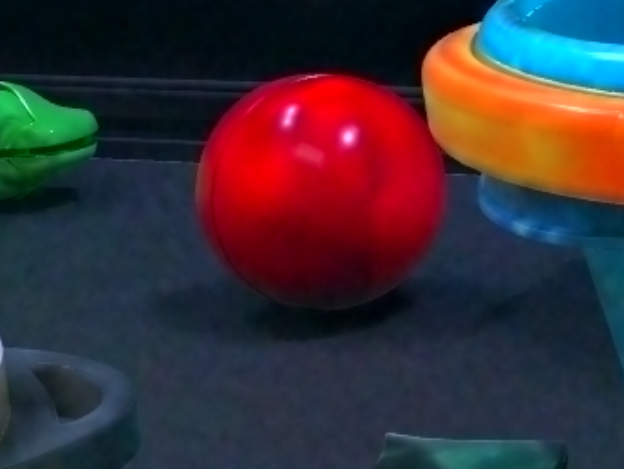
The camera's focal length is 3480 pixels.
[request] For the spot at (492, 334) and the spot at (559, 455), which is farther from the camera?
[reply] The spot at (492, 334).
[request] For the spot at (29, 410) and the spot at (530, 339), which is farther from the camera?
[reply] The spot at (530, 339).
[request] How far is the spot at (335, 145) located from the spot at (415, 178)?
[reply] 2.1 centimetres.
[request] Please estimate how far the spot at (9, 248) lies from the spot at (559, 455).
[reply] 32.1 centimetres.
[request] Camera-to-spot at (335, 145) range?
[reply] 78.7 centimetres.
